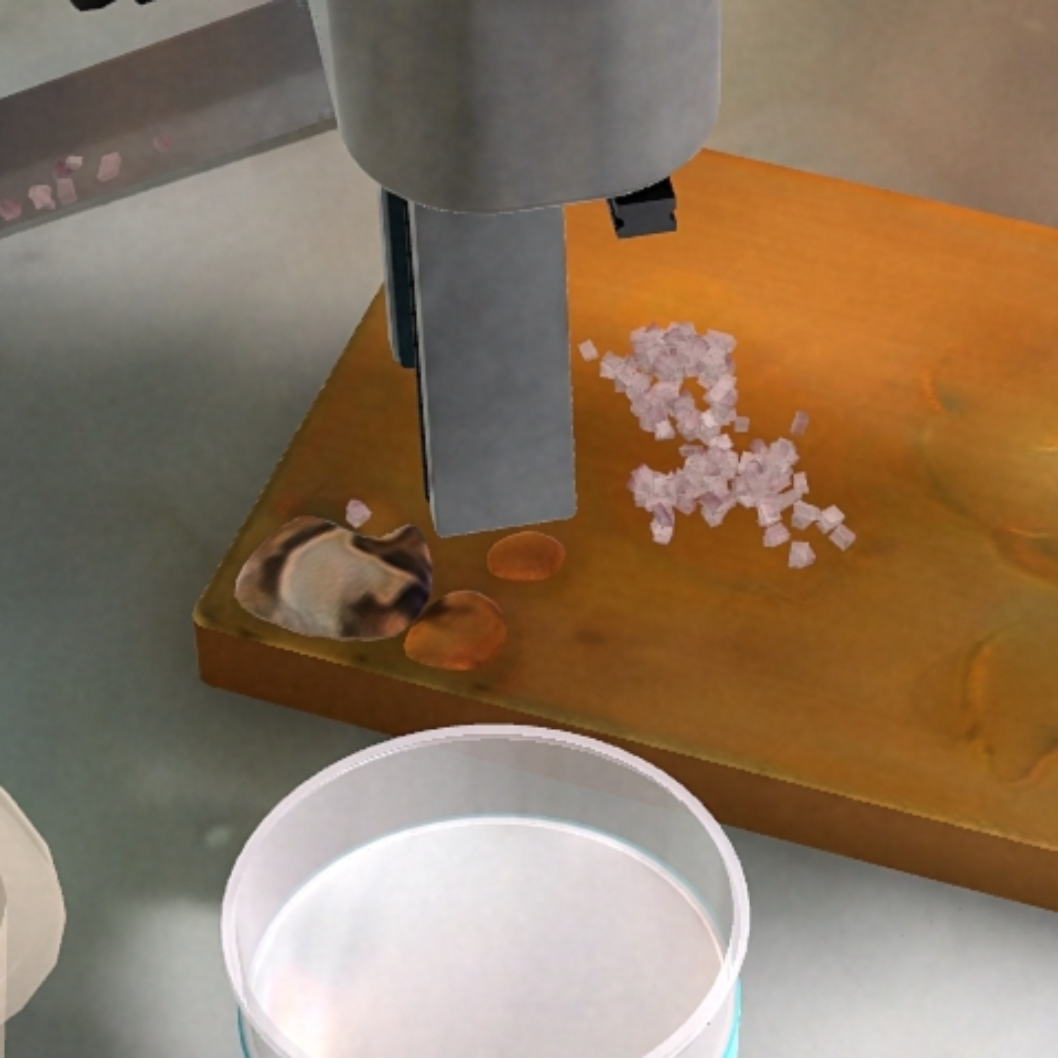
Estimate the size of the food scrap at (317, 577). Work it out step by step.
Actual size ≈ 3.0 cm
Opposite edges: (240, 571), (431, 587)
Size in pixels = √((431 − 240)² + (587 − 571)²) = 192 px
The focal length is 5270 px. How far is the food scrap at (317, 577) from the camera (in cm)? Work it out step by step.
Distance from the camera = focal length × actual size ÷ size in pixels = 5270 × 3.0 ÷ 192 = 82.3 cm
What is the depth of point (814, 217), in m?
0.876
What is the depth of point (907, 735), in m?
0.789
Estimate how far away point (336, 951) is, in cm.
70.4
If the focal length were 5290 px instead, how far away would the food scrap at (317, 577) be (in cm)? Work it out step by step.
Distance from the camera = focal length × actual size ÷ size in pixels = 5290 × 3.0 ÷ 192 = 82.7 cm
